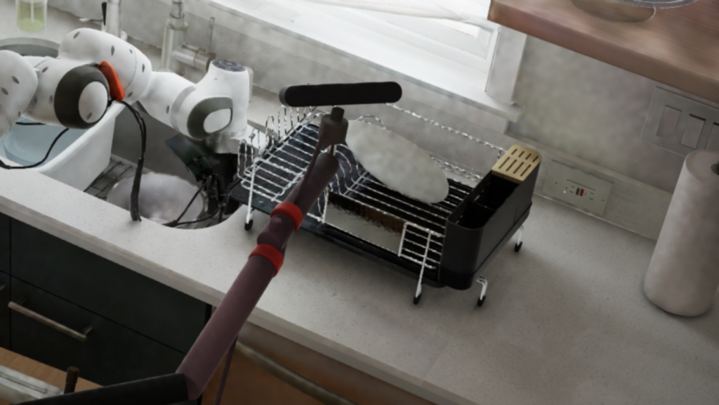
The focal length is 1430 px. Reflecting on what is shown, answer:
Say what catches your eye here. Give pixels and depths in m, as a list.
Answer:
- utensil holder (475, 224): 2.488 m
- tap lever (204, 61): 2.943 m
- wooden knife block (524, 159): 2.579 m
- plate (405, 175): 2.556 m

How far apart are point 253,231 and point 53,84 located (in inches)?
18.76

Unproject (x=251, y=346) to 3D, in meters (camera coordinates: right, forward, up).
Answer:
(-0.190, 2.513, -0.252)

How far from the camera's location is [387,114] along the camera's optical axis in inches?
114.61

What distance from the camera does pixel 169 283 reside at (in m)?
2.512

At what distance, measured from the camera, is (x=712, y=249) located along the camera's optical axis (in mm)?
2501

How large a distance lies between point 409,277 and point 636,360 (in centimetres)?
42.4

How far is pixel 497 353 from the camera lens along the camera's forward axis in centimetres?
243.9

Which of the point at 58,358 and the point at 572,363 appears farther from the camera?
the point at 58,358

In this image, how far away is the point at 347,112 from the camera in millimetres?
2952

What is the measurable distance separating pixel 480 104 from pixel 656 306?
514mm

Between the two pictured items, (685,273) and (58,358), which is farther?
(58,358)

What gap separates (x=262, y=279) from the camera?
1.844 m

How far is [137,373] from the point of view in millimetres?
2703

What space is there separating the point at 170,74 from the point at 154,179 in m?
0.282

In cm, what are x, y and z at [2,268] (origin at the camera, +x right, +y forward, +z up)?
(-67.9, 272.5, -12.5)

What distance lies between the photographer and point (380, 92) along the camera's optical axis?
6.603ft

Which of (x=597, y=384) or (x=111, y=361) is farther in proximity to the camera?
(x=111, y=361)
